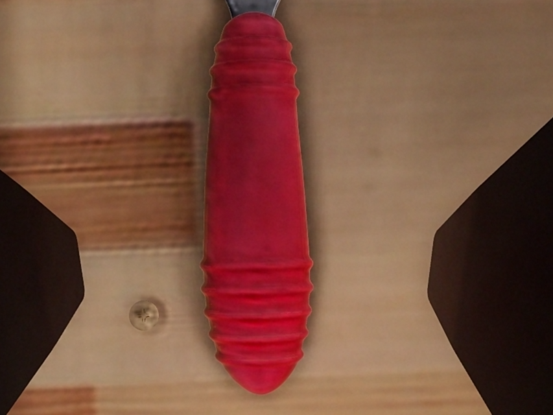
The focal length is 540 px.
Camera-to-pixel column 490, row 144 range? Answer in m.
0.127 metres

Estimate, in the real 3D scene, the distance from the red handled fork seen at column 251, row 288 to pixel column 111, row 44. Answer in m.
0.068 metres

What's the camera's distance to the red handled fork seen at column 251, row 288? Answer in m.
0.110 metres

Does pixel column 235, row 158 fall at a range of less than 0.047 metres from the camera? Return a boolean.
false

